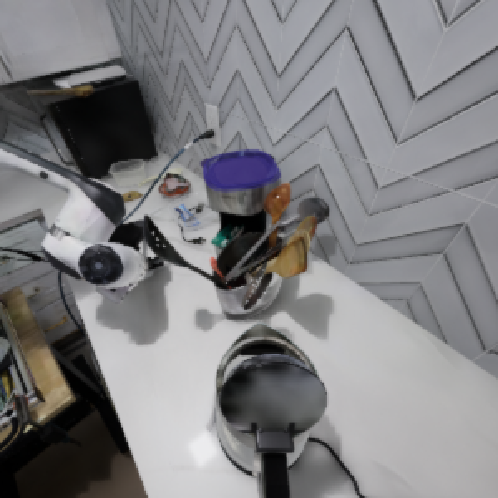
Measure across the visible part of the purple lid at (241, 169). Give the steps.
Actual size ≈ 17.4 cm
Opposite edges: (204, 176), (276, 164)
Size in the image = √((276 − 204)² + (176 − 164)²) = 73 px
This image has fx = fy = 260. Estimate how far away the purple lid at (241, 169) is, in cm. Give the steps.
Distance from the camera = focal length × actual size / size in the image = 260 × 17.4 / 73 = 62.0 cm
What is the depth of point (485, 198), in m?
0.38
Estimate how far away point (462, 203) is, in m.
0.41
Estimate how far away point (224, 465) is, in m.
0.44
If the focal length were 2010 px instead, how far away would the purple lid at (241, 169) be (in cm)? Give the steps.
Distance from the camera = focal length × actual size / size in the image = 2010 × 17.4 / 73 = 479.1 cm
